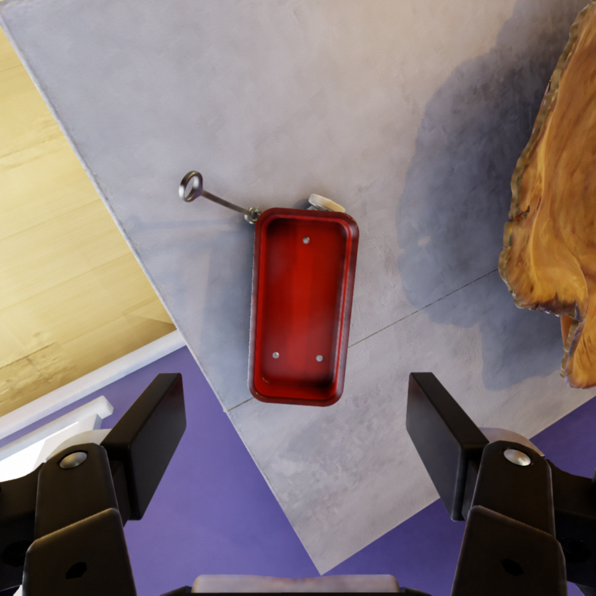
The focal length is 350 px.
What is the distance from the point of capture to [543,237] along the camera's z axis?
24.6 cm

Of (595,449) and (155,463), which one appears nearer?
(155,463)

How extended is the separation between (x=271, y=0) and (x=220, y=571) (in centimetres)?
51.7

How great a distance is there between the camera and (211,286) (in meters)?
0.197

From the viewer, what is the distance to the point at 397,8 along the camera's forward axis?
0.597 feet

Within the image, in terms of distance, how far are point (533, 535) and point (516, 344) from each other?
0.310 m

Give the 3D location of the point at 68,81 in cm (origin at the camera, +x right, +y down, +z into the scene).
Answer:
(-9.7, -9.2, 14.7)

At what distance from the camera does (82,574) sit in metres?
0.045

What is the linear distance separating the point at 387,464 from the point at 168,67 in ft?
1.057

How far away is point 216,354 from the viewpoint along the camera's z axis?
21.3cm

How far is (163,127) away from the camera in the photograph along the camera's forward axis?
0.538 ft

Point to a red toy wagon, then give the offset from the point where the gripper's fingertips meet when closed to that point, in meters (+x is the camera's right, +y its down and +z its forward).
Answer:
(286, 362), offset (-0.006, 0.005, 0.071)

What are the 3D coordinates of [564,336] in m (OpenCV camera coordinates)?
(0.211, 0.031, 0.274)

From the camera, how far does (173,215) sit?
0.178 m

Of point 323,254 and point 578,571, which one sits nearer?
point 578,571

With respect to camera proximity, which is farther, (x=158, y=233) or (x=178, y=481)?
(x=178, y=481)

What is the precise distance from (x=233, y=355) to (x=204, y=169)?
0.361 ft

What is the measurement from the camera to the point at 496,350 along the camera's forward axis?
0.304m
